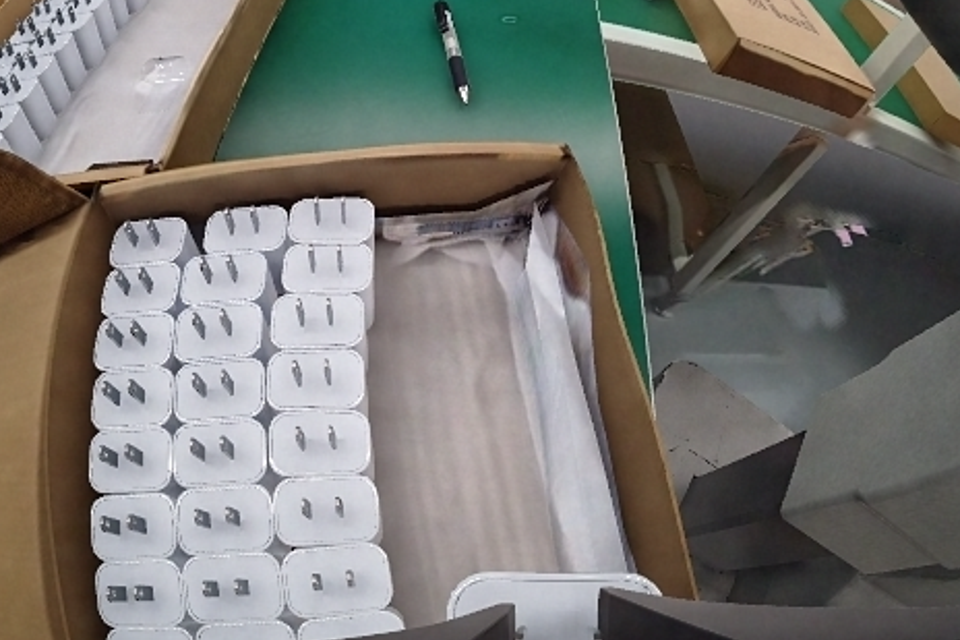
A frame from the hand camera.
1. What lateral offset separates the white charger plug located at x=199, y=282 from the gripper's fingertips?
left 15.9 cm
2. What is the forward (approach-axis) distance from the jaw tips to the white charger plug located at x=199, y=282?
12.4 cm
